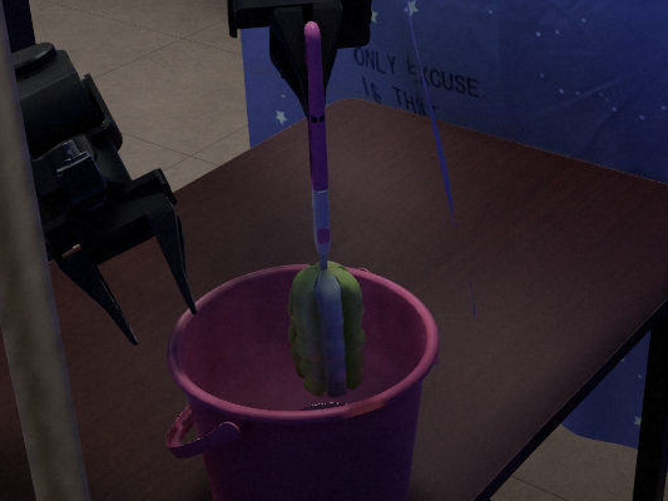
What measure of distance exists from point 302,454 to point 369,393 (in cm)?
18.0

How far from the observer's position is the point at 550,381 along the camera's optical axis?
1214 mm

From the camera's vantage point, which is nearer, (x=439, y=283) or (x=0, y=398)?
(x=0, y=398)

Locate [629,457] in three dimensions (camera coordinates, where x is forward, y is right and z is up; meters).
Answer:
(2.236, 0.520, -0.365)

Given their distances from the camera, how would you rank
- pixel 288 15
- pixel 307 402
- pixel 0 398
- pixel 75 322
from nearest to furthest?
1. pixel 288 15
2. pixel 307 402
3. pixel 0 398
4. pixel 75 322

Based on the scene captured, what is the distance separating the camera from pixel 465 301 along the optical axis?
1339 mm

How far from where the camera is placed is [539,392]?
1.200 metres

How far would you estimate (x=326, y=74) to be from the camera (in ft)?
2.801

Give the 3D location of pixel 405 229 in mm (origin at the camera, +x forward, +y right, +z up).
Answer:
(1473, 83, 24)

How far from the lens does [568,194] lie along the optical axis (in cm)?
153.1

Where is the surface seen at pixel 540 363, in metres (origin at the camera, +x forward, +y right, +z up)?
(1.239, 0.201, -0.110)

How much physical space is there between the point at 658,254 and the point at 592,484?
2.871ft

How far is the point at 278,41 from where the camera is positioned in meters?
0.887

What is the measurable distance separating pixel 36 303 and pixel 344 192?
106.9 cm

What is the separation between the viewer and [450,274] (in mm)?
1385

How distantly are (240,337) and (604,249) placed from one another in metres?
0.522

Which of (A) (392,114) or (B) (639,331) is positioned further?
(A) (392,114)

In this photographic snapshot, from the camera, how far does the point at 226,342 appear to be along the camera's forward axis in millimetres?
1059

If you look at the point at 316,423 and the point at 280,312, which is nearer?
the point at 316,423

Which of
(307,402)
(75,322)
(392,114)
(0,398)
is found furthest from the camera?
(392,114)

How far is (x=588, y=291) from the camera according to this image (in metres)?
1.347

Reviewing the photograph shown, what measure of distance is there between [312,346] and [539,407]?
1.091 feet

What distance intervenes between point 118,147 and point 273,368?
243mm
